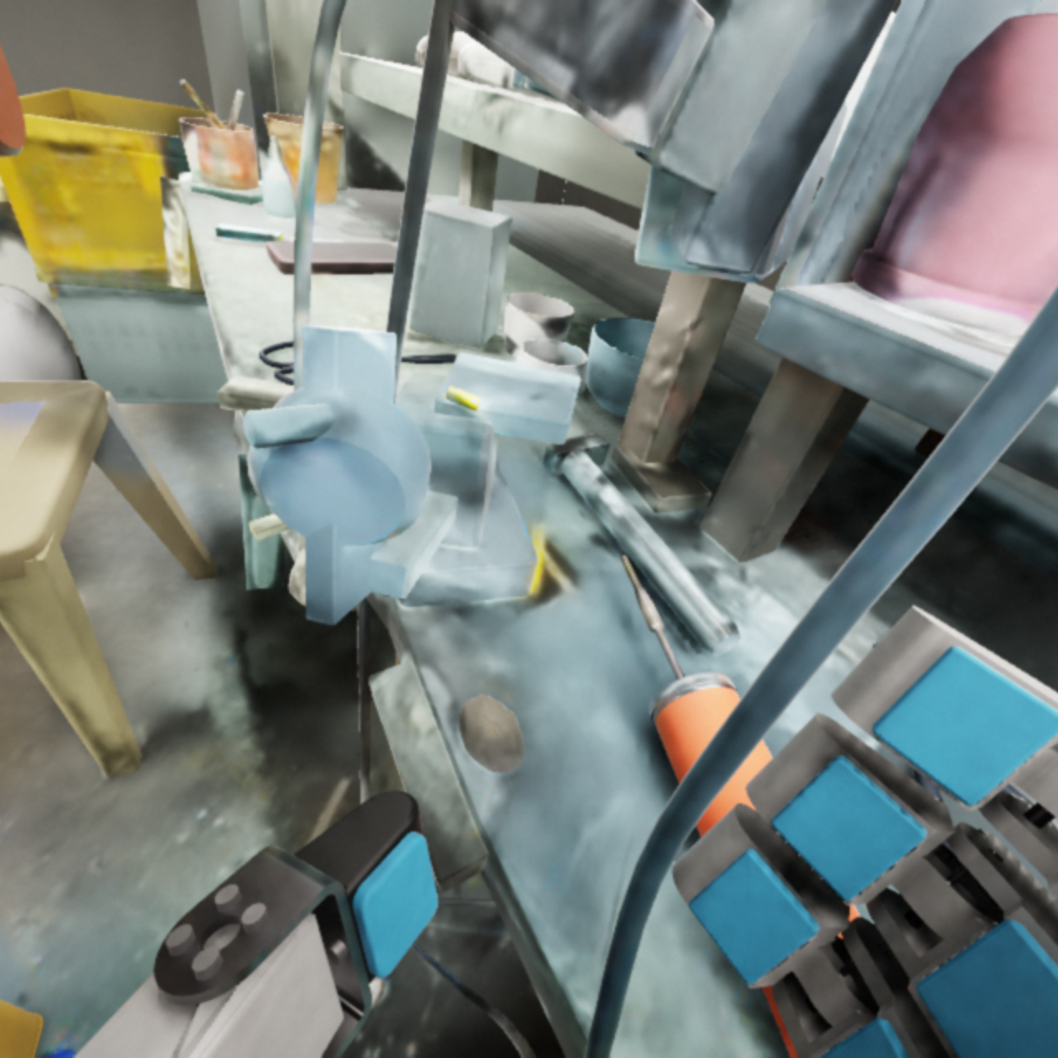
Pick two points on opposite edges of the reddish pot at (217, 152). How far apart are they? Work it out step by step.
Real size ≈ 10.6 cm
Opposite edges: (181, 140), (251, 128)
Apparent size = √((251 − 181)² + (140 − 128)²) = 71 px
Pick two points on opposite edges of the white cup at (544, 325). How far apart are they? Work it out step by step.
Real size ≈ 6.3 cm
Opposite edges: (504, 325), (570, 325)
Apparent size = 570 − 504 = 66 px
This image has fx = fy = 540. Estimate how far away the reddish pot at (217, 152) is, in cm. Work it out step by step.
Distance from the camera = focal length × real size / apparent size = 540 × 10.6 / 71 = 80.6 cm
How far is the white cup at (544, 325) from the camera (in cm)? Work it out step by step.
Distance from the camera = focal length × real size / apparent size = 540 × 6.3 / 66 = 51.5 cm
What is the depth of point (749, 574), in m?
0.337
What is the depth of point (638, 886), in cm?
11.9
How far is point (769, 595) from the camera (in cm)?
32.5
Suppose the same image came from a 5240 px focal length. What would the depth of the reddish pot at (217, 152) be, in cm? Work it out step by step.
Distance from the camera = focal length × real size / apparent size = 5240 × 10.6 / 71 = 782.3 cm
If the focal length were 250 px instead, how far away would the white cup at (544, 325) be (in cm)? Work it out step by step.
Distance from the camera = focal length × real size / apparent size = 250 × 6.3 / 66 = 23.9 cm
